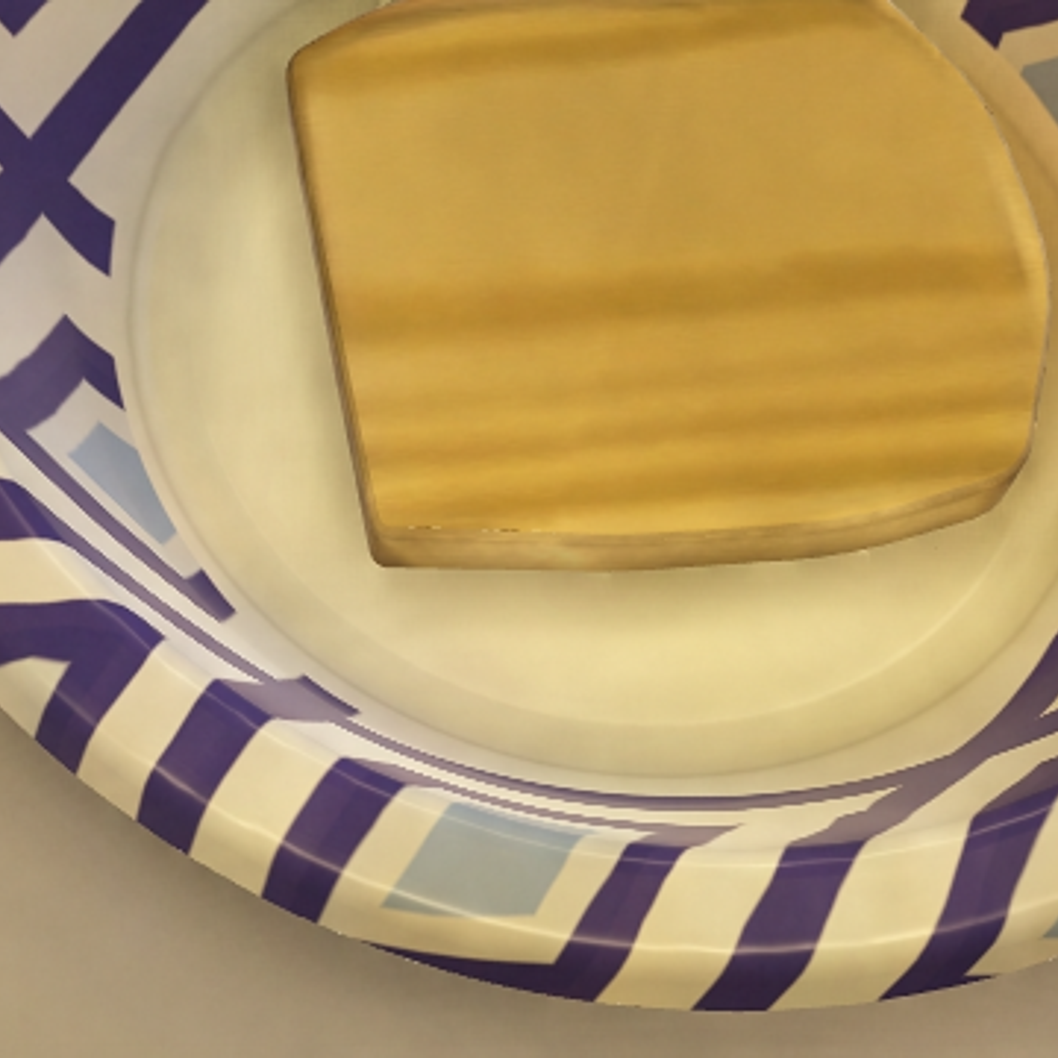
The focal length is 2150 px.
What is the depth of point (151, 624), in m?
0.161
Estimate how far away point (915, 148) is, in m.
0.221
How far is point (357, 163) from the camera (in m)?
0.212
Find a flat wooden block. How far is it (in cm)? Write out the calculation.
Position in the image: (568, 354)
Edges: (317, 286), (1051, 286)
Span in the image = 1051 − 317 = 734 px
Real span ≈ 7.3 cm
Depth = focal length × real span ÷ span in the image = 2150 × 7.3 ÷ 734 = 21.4 cm
